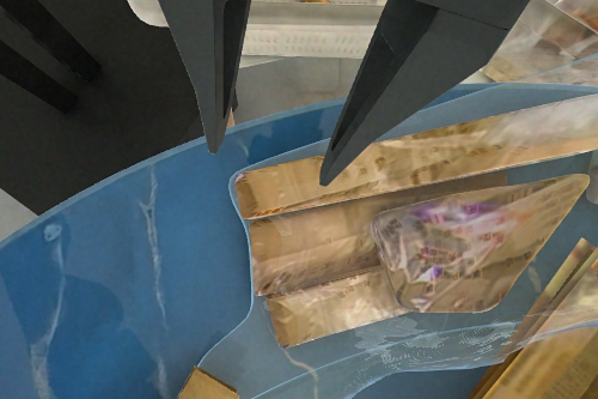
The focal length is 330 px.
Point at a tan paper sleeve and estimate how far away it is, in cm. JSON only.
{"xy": [286, 319], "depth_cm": 22.8}
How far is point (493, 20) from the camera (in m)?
0.077
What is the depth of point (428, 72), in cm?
8.9
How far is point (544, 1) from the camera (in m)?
0.397
